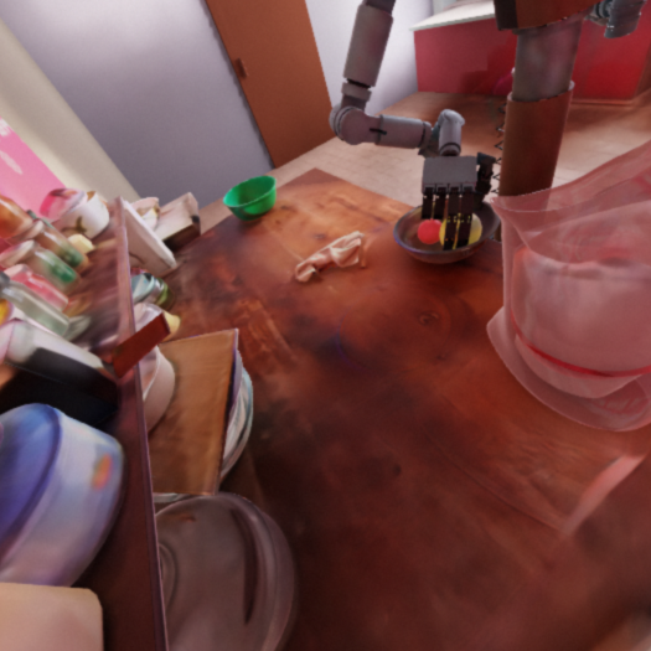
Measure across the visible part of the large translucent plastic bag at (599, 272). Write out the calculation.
Real size ≈ 34.9 cm
Endpoints: (569, 419), (624, 152)
Size in pixels = √((624 − 569)² + (419 − 152)²) = 273 px
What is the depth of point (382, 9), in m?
0.654
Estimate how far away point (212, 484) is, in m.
0.377
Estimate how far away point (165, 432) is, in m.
0.455
